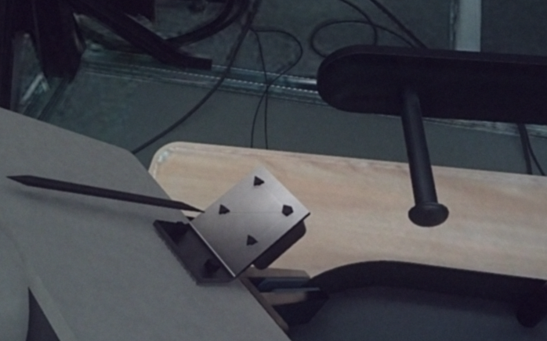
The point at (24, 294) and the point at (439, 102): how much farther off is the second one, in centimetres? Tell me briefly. Close to 3.0 centimetres.
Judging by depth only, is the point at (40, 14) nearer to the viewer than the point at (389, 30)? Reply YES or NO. YES
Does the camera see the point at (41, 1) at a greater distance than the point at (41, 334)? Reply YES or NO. YES
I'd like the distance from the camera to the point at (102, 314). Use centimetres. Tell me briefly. Approximately 12.0 centimetres.
